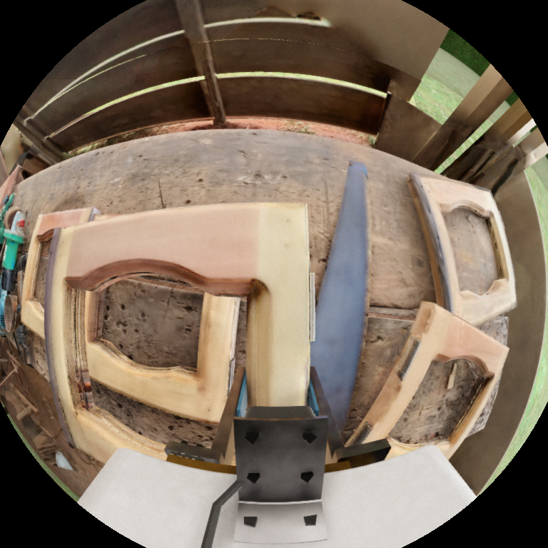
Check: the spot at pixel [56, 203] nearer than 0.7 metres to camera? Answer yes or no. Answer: Yes.
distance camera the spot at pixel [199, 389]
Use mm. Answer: Approx. 232 millimetres.
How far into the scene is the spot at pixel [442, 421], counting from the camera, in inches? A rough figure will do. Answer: Approx. 9 inches.
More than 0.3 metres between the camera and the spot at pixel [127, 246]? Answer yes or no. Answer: No.
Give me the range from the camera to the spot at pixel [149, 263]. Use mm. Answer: Approx. 150 millimetres.
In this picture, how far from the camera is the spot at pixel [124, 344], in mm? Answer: Approx. 265 millimetres.
